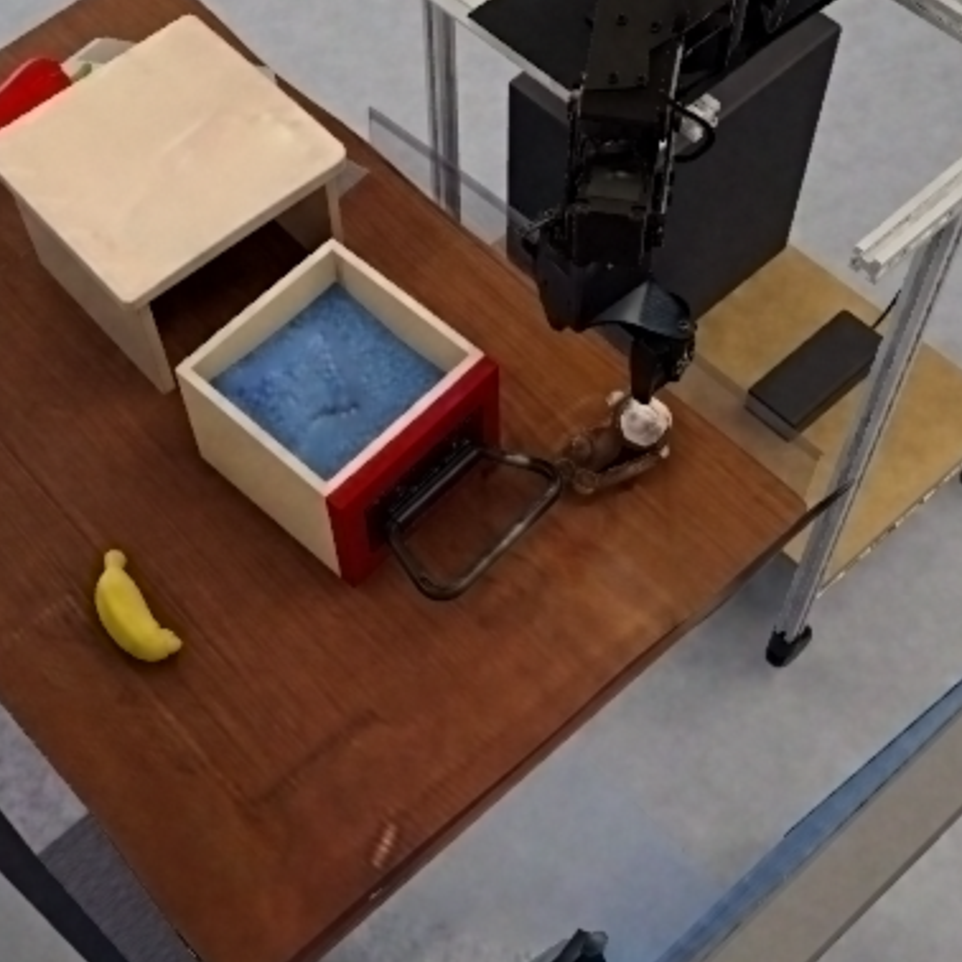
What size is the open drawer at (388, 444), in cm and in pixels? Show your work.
True size: about 18.7 cm
Opposite edges: (239, 313), (508, 549)
Size in pixels = sqrt((508 - 239)^2 + (549 - 313)^2) = 358 px
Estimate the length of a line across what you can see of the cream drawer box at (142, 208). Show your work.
True size: about 17.5 cm
Opposite edges: (58, 281), (281, 89)
Size in pixels = sqrt((281 - 58)^2 + (281 - 89)^2) = 294 px
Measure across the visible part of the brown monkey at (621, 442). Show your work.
True size: about 6.7 cm
Opposite edges: (576, 490), (660, 402)
Size in pixels = sqrt((660 - 576)^2 + (490 - 402)^2) = 122 px
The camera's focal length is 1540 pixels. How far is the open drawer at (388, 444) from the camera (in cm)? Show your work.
Depth = focal length * true size / size in pixels = 1540 * 18.7 / 358 = 80.4 cm
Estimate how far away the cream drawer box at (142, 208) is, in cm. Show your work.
Depth = focal length * true size / size in pixels = 1540 * 17.5 / 294 = 91.7 cm
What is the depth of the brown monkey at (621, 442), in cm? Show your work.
Depth = focal length * true size / size in pixels = 1540 * 6.7 / 122 = 84.6 cm
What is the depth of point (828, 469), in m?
1.460
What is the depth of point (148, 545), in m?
0.843
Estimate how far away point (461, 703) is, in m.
0.785
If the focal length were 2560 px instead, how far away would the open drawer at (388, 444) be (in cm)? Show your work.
Depth = focal length * true size / size in pixels = 2560 * 18.7 / 358 = 133.7 cm
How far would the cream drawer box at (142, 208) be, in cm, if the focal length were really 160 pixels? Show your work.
Depth = focal length * true size / size in pixels = 160 * 17.5 / 294 = 9.5 cm
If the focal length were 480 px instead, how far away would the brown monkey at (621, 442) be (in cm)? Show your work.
Depth = focal length * true size / size in pixels = 480 * 6.7 / 122 = 26.4 cm
